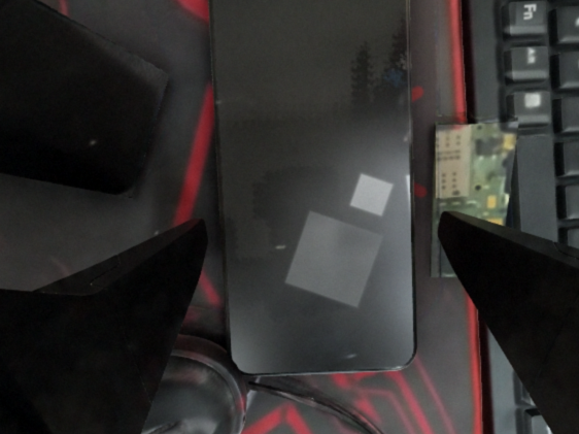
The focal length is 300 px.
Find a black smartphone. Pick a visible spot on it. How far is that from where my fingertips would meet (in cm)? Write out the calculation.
Where the fingertips would meet: pixel (322, 228), depth ≈ 11.2 cm
Black smartphone: pixel (328, 226), depth ≈ 11.7 cm
Ahead = object depth − fingertip depth = 11.7 − 11.2 = 0.5 cm
Right of the fingertips ≈ 0.3 cm
Down from the fingertips ≈ -0.1 cm
Straight-line distance = √(ahead² + right² + down²) = √(0.5² + 0.3² + (-0.1)²) = 0.6 cm
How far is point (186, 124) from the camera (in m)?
0.123
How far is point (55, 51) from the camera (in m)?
0.091
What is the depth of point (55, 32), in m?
0.090
